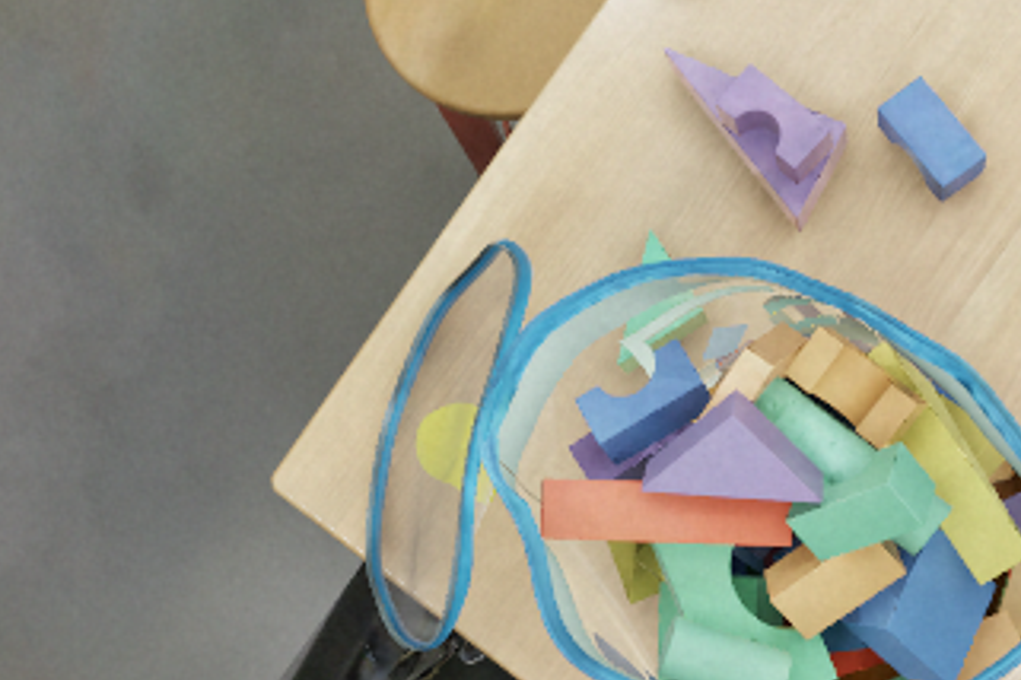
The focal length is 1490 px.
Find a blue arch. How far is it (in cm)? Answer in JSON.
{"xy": [650, 408], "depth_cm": 90.5}
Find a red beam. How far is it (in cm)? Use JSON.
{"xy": [761, 522], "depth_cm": 88.6}
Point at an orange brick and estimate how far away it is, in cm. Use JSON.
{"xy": [828, 583], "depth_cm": 88.9}
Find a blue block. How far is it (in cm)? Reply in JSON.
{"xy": [892, 624], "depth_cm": 88.4}
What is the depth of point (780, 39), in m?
1.116
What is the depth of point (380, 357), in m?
1.159
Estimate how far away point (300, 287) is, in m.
2.289
